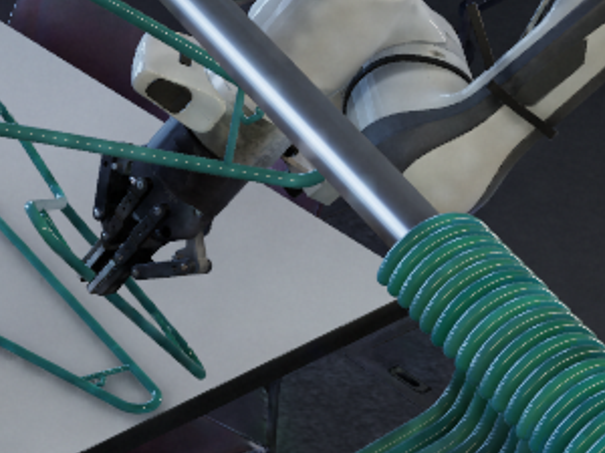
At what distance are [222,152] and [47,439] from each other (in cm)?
48.0

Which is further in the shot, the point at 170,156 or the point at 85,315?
the point at 85,315

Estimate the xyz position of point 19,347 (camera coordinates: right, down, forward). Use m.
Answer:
(-0.248, 0.106, 2.599)

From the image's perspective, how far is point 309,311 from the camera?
107.23 inches

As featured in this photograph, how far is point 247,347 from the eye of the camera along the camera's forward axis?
104.78 inches

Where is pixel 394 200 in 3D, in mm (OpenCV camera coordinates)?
(38, -11, 1233)

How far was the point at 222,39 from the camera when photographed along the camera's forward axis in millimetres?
1341

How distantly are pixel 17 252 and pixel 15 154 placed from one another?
0.176m

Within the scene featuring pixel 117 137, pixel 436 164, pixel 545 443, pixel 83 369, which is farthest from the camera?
pixel 117 137

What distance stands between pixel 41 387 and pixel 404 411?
1.377 metres

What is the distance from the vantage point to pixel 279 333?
8.815ft

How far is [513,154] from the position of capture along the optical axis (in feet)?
6.774

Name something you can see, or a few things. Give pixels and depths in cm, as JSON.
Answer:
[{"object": "green coat hanger", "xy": [51, 230], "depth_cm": 215.4}, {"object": "clothes rack", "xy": [386, 208], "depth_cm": 123.3}]

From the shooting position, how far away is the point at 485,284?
1174 mm

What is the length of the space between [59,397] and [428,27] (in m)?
0.614

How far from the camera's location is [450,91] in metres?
2.077

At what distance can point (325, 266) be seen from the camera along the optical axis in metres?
2.791

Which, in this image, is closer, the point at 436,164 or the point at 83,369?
the point at 436,164
